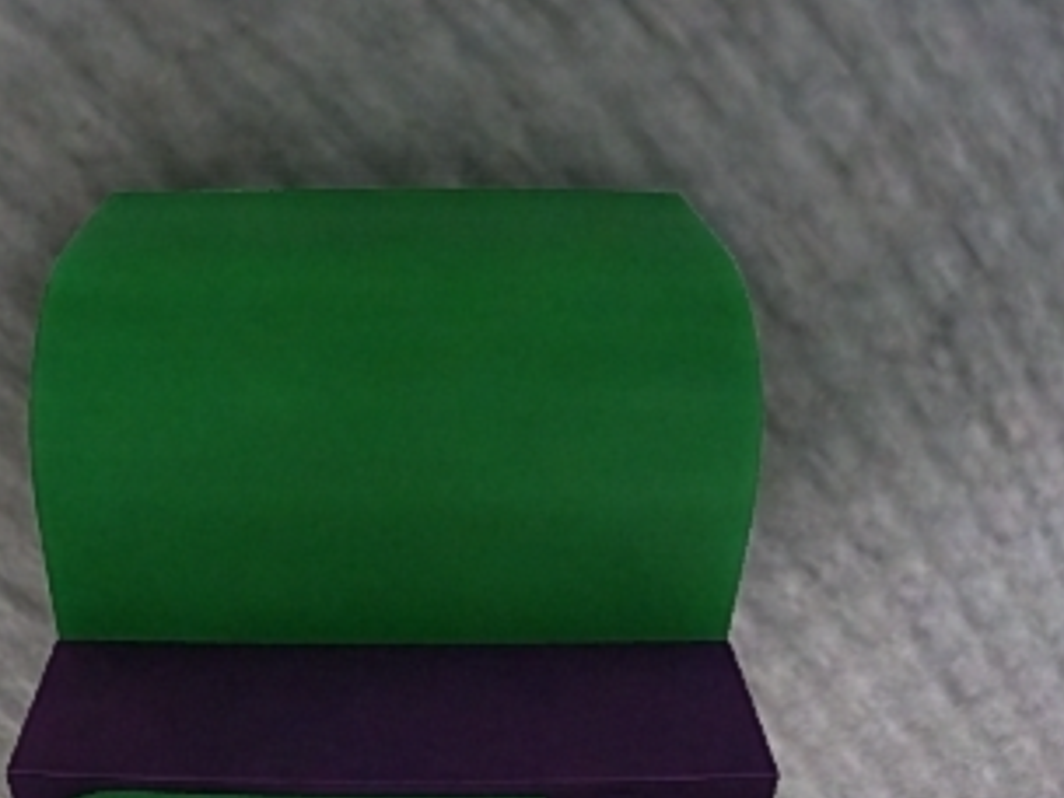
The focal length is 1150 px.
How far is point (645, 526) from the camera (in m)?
0.097
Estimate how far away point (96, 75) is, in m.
0.115
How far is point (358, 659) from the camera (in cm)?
10.1
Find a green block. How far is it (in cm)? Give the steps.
Location: (572, 453)
Endpoints: (28, 416), (762, 416)
Apparent size = 762 − 28 = 734 px
Real size ≈ 6.3 cm
Depth = focal length × real size / apparent size = 1150 × 6.3 / 734 = 9.9 cm
